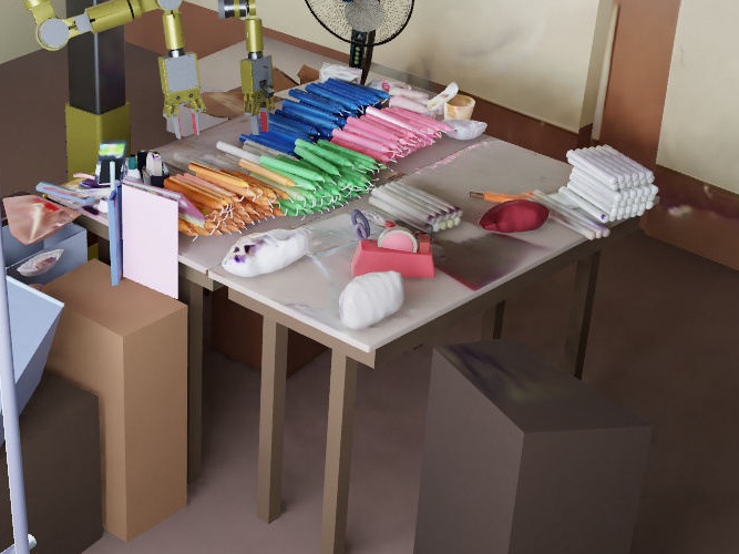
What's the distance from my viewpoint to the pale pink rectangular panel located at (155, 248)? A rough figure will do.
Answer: 3.6 m
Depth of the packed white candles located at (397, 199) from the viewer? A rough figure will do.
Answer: 3.8 m
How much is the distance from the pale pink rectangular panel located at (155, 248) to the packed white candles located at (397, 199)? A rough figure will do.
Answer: 0.7 m
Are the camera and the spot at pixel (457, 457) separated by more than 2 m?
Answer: yes
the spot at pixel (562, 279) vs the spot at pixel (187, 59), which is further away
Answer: the spot at pixel (562, 279)
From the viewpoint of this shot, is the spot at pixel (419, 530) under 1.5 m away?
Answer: no
